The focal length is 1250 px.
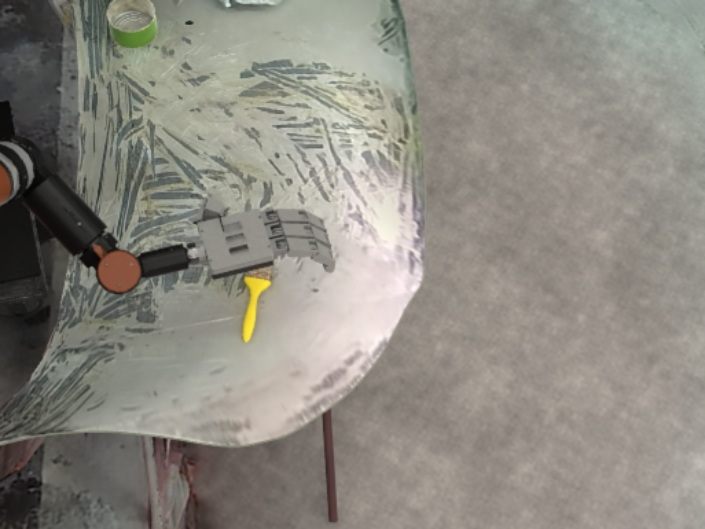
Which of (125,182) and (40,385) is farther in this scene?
(125,182)

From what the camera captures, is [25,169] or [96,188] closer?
[25,169]

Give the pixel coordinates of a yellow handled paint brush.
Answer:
[263, 280]

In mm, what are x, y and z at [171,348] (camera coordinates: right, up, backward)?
(-345, -160, -2391)

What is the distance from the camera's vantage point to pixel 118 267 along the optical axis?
6.817ft

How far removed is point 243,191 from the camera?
2.539m

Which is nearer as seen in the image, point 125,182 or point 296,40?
point 125,182

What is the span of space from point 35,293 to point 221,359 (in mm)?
945

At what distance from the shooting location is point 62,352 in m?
2.377

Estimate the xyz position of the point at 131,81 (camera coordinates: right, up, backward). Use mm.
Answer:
(-462, 381, -2643)

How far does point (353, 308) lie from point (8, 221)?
1.095 meters

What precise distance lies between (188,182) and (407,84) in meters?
0.532

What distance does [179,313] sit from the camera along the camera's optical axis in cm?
242.3

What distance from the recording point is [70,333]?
239.6cm

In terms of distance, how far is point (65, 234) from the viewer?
2.101 m

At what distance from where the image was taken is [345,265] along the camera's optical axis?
2.494m

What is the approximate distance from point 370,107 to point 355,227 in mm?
291

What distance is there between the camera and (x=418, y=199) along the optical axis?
8.497ft
